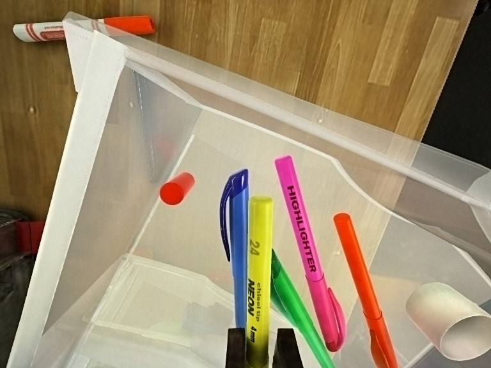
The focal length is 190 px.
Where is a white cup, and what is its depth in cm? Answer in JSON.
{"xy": [431, 303], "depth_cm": 11.7}
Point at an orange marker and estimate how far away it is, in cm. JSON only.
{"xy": [346, 225], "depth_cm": 10.3}
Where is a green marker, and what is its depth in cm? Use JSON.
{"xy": [319, 351], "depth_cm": 12.6}
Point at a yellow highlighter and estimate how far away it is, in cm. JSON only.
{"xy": [261, 237], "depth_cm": 6.7}
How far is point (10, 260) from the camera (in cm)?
24.0
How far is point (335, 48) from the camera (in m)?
0.21
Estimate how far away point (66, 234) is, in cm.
3.7
